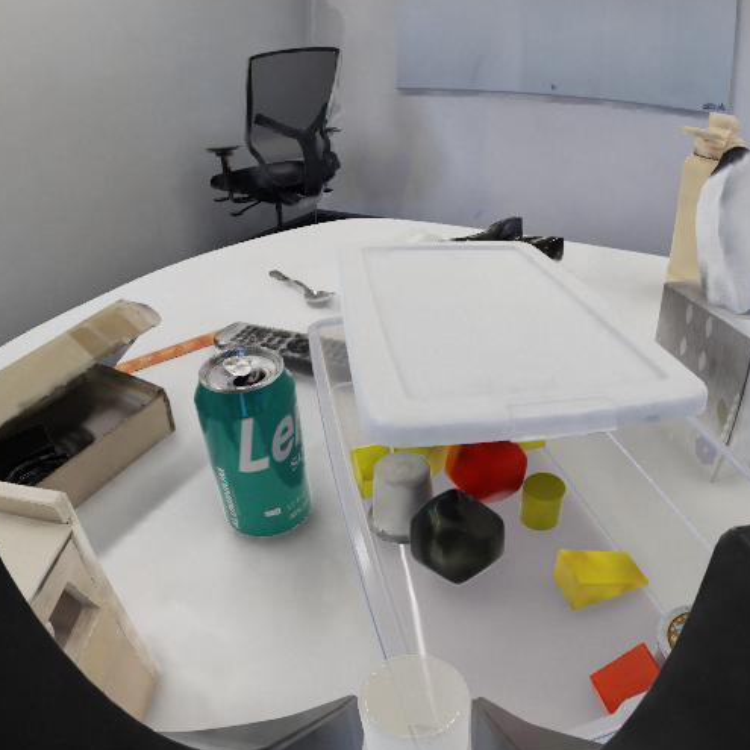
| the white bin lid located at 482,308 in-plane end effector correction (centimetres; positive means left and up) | (-3.6, 2.6) |
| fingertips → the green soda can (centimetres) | 24.4 |
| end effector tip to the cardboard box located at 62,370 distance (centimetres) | 36.0 |
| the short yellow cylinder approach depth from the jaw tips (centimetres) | 24.3 |
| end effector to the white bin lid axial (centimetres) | 33.0 |
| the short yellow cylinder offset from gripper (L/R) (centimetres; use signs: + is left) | -6.8 |
